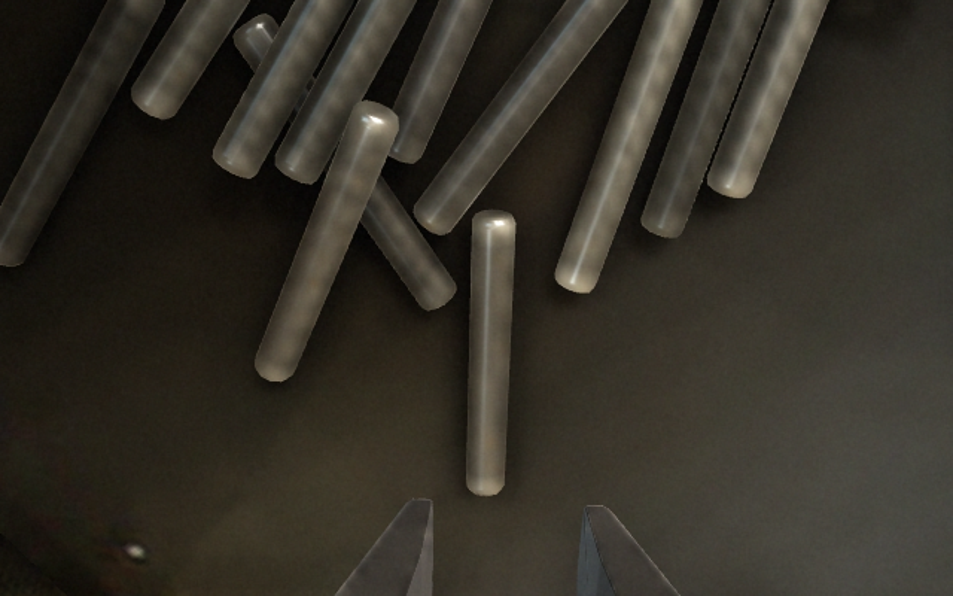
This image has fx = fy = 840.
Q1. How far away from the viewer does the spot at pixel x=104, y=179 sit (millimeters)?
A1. It's roughly 142 mm from the lens.

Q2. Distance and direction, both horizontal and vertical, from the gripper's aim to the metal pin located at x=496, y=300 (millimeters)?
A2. Go 2 mm to the left and 15 mm up.

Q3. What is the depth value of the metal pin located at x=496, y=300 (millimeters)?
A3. Estimated at 141 mm.

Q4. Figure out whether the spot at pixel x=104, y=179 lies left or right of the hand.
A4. Pretty sure it's left.

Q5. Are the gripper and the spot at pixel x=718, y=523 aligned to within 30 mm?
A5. No

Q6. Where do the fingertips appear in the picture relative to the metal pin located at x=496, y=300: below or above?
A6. The fingertips appear below the metal pin located at x=496, y=300 in the picture.

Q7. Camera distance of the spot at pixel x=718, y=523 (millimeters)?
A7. I'd estimate 165 mm.

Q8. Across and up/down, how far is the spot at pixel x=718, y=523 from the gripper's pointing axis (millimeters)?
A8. The sideways and vertical offset from the gripper's axis to the spot at pixel x=718, y=523 is 42 mm to the right and 35 mm down.

